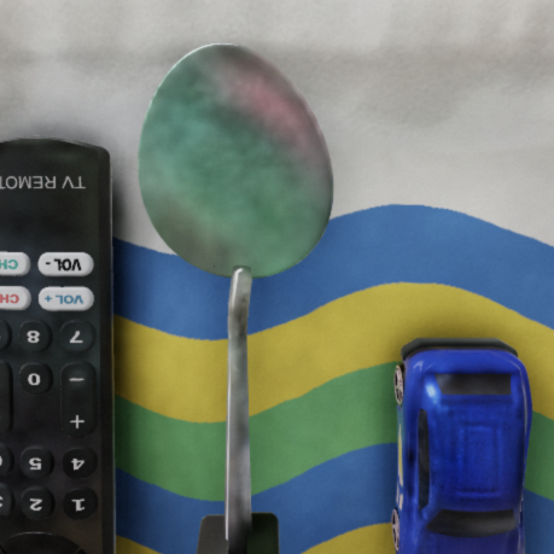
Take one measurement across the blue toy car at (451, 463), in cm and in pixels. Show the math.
Actual size ≈ 3.1 cm
Edges: (397, 463), (526, 465)
Size in the image = √((526 − 397)² + (465 − 463)²) = 129 px
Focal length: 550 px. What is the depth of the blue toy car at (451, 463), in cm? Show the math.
Depth = focal length × actual size ÷ size in the image = 550 × 3.1 ÷ 129 = 13.2 cm
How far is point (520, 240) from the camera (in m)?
0.150
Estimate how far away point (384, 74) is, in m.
0.144
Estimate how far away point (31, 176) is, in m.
0.141
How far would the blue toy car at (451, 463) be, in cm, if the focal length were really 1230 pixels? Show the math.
Depth = focal length × actual size ÷ size in the image = 1230 × 3.1 ÷ 129 = 29.6 cm
